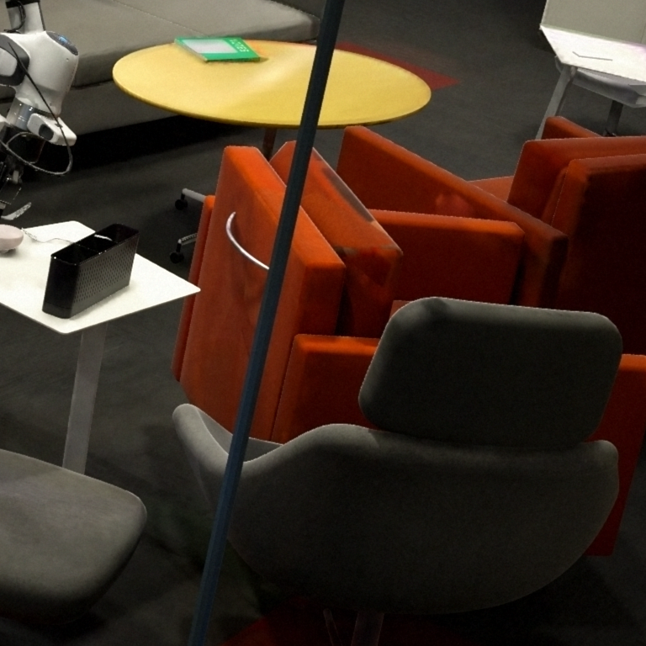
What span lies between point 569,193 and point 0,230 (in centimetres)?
154.6

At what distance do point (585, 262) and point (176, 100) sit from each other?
4.260 feet

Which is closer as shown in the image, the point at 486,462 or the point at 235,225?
the point at 486,462

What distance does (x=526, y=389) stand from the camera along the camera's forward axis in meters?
3.04

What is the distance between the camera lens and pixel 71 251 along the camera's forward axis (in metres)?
3.55

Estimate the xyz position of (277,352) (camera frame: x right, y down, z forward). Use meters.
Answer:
(-0.091, 0.059, 3.868)

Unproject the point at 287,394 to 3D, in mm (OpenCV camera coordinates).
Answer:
(-71, 143, 3793)

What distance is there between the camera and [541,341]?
9.826ft

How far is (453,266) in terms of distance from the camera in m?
4.62

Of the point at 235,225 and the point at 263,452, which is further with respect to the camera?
the point at 235,225

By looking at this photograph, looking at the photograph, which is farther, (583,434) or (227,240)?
(227,240)

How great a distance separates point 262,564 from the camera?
3.28 meters

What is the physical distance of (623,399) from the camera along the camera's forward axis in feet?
13.09

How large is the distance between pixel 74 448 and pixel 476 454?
962mm

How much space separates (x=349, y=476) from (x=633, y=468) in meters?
1.15

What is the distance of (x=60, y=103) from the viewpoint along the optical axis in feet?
11.46

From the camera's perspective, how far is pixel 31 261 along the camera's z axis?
146.74 inches

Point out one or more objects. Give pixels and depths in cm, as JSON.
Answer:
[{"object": "pale pink tableware", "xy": [7, 235], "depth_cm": 372.0}, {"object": "grey lounge chair", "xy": [446, 391], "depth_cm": 301.3}]
